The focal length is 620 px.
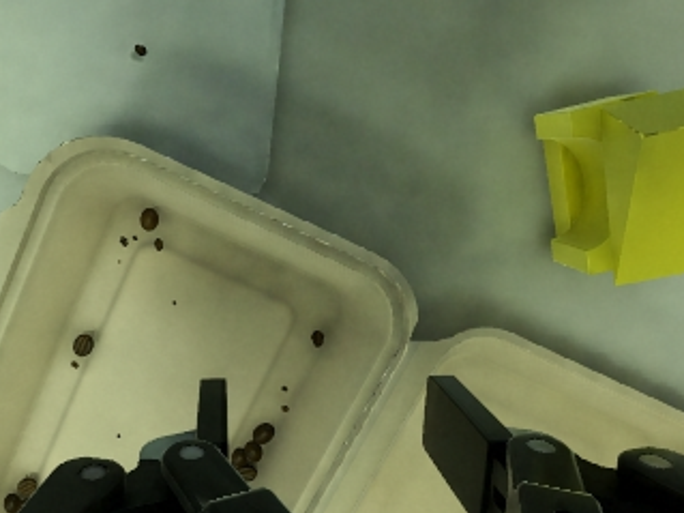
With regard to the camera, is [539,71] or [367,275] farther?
[539,71]

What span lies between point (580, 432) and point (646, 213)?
11.9 cm

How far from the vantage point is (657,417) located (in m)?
0.28

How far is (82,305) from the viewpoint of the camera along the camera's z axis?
26.6cm

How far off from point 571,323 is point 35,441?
25.4 centimetres

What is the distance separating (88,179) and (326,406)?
0.14 m

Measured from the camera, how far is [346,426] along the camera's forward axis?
25.1cm

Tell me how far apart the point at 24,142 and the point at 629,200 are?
23.3cm

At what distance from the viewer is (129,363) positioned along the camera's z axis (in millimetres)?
270

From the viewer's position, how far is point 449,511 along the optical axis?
29.9cm

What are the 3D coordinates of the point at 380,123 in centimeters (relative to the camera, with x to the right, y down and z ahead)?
(1.4, -5.5, 27.2)

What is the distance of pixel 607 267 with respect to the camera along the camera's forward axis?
24.7 cm

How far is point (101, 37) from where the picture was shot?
0.25m

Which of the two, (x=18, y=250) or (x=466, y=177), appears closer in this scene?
(x=18, y=250)

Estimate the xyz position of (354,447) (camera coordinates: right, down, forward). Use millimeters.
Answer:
(4, 77, 251)

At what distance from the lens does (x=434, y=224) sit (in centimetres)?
28.2

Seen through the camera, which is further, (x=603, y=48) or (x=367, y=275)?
(x=603, y=48)
